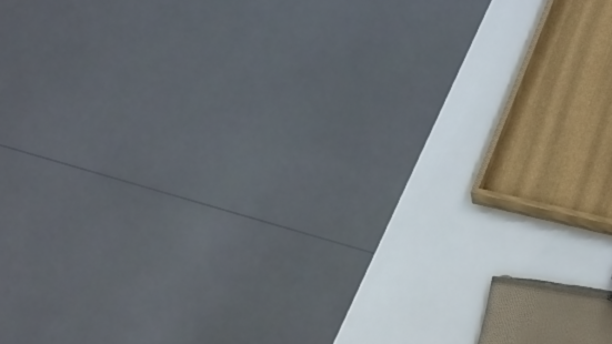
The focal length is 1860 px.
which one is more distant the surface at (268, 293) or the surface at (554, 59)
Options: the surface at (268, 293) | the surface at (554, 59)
the surface at (268, 293)
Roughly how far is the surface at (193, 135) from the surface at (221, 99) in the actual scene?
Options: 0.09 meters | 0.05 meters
0.09 meters
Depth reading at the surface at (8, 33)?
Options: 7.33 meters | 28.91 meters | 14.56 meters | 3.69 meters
3.69 meters
